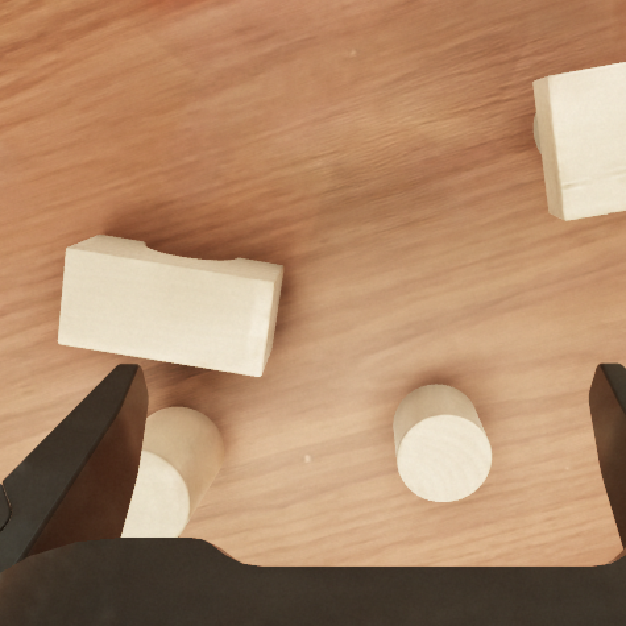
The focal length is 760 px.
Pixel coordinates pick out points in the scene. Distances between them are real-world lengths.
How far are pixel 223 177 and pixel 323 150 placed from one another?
33 millimetres

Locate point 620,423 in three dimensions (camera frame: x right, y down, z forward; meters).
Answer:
(0.053, 0.019, 0.130)

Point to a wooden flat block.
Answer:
(614, 110)

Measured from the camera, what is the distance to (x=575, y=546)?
266 millimetres

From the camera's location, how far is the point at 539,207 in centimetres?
23.9

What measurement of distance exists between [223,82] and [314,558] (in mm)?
165

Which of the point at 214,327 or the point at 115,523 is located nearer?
the point at 115,523

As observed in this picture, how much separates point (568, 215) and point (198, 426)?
5.53 inches

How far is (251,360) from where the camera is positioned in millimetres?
226

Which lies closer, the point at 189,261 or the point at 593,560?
the point at 189,261

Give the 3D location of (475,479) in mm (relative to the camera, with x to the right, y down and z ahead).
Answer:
(49, 51, 230)

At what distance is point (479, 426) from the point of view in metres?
0.228

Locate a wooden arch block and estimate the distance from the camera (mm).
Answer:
[182, 295], 223 mm

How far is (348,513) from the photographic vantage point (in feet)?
0.879

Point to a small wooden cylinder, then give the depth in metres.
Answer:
(428,461), 0.230 metres

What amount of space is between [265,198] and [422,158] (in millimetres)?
51

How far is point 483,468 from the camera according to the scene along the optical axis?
229mm

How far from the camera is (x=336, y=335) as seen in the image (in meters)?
0.253

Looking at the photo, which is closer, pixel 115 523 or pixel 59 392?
pixel 115 523

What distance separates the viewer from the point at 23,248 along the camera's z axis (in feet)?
0.828
